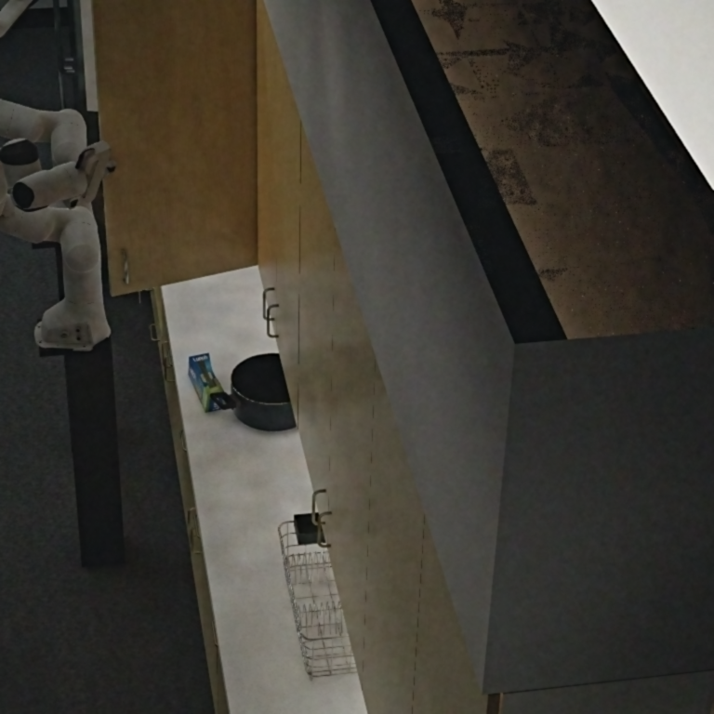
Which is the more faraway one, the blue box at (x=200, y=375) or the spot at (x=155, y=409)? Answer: the spot at (x=155, y=409)
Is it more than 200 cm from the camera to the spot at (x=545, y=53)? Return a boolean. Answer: true
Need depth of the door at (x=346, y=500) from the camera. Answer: 397 cm
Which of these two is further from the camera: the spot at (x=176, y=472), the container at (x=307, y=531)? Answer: the spot at (x=176, y=472)
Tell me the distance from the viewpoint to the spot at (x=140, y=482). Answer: 636 cm
